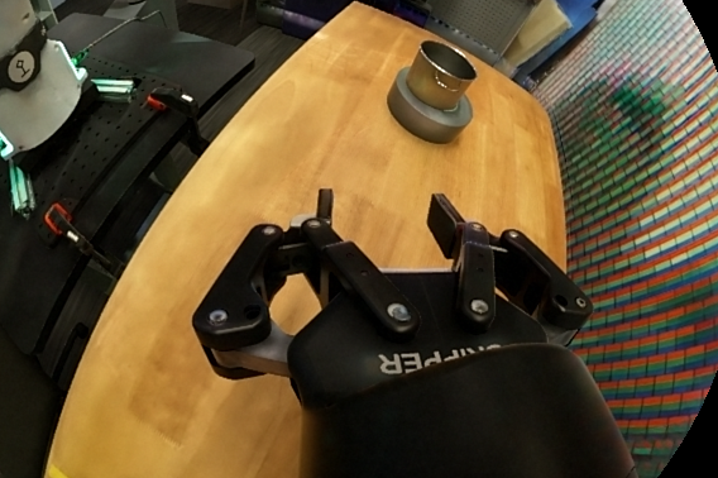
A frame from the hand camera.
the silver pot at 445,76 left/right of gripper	right
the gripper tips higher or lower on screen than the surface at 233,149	lower
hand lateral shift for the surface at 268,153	left 4 inches
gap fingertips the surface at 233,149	10 inches
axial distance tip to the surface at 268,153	8 inches
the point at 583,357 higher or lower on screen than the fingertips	lower
